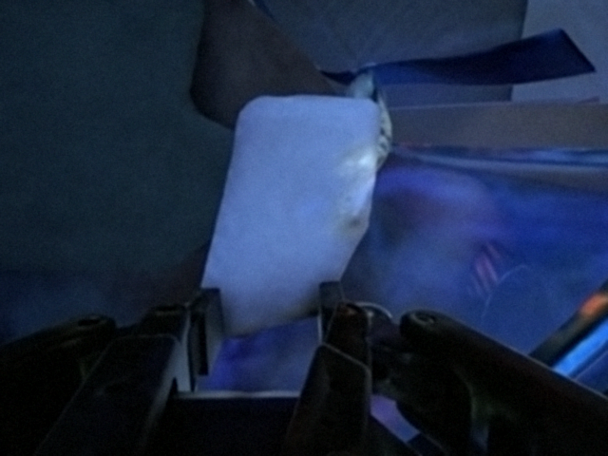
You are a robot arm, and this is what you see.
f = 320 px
- Tell which is farther away: the surface at (135, 198) or the white rounded block seen at (279, 237).
- The surface at (135, 198)
- Depth estimate for the surface at (262, 125), please.
- Approx. 10 cm
- Which object lies further away from the lens, the surface at (141, 273) or the surface at (559, 406)?
- The surface at (141, 273)
